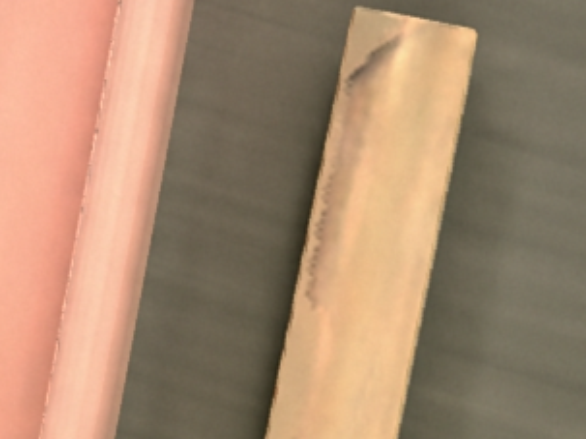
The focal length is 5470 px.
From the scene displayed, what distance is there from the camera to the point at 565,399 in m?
0.551

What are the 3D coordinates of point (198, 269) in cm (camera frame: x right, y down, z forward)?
(-1.0, 0.5, 55.3)

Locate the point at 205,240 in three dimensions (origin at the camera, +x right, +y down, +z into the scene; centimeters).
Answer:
(-0.9, 0.2, 55.3)

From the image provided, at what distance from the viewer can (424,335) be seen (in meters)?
0.552

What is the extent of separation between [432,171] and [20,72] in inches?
1.86

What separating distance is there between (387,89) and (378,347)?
0.083 feet

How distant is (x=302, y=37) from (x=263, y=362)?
34 millimetres

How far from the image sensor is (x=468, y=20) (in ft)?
1.827

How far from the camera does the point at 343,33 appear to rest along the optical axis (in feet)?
1.826

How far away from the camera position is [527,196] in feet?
1.818

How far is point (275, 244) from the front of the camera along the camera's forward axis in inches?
21.79

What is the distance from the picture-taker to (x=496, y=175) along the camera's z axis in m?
0.554

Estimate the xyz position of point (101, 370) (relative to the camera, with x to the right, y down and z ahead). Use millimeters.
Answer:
(-16, 13, 466)

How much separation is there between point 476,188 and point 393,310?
0.097 feet

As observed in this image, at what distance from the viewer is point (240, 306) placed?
0.552 meters

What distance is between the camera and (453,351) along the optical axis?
55.2 cm
